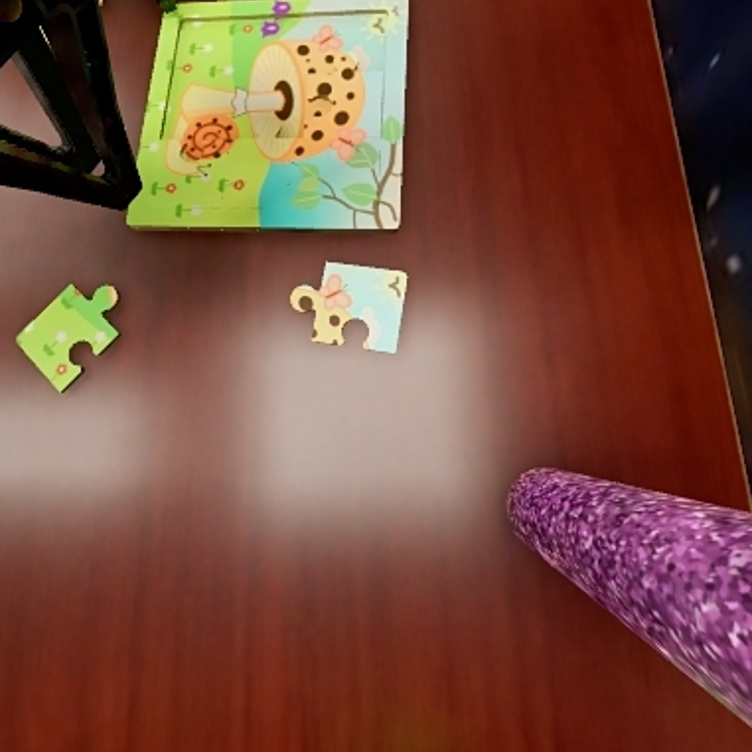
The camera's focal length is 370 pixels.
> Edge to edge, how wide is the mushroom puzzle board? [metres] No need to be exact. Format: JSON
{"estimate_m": 0.14}
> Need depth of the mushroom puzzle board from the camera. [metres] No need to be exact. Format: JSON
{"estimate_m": 0.22}
